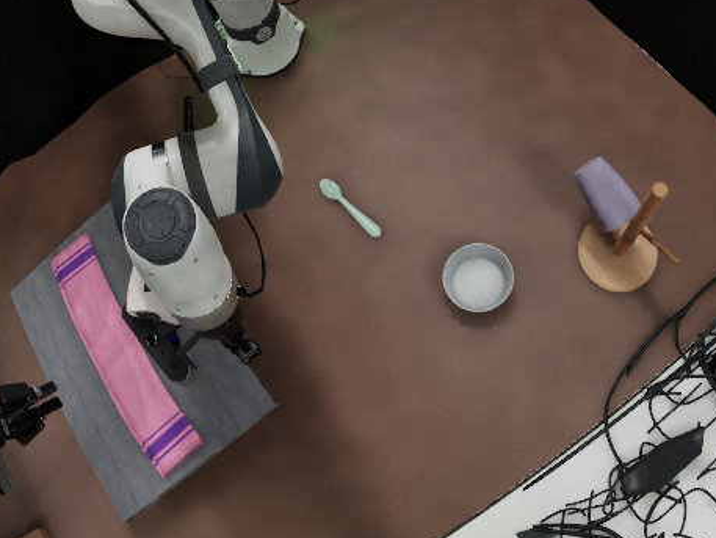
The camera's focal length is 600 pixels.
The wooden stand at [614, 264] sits 97.9 cm from the camera.
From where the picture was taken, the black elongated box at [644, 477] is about 85.5 cm away.
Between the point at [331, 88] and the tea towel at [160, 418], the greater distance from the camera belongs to the point at [331, 88].
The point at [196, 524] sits 100.7 cm from the camera.
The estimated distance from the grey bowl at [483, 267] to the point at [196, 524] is 69.6 cm.
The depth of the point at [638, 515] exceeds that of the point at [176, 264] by 32.8 cm.
